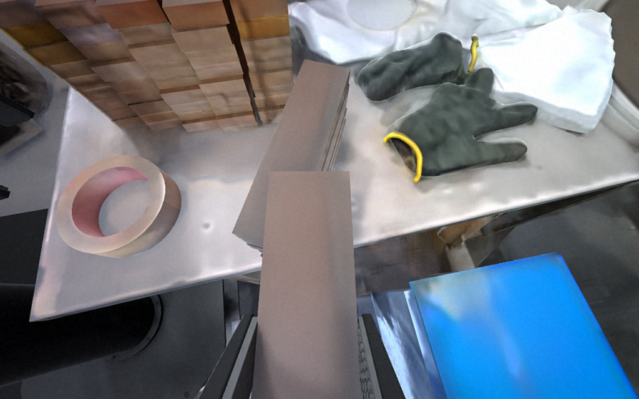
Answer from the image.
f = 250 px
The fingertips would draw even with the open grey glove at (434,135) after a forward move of 222 mm.
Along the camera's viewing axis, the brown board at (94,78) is 261 mm out.
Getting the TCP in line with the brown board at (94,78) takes 233 mm to the left and 152 mm up.
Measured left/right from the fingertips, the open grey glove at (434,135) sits 151 mm to the right.
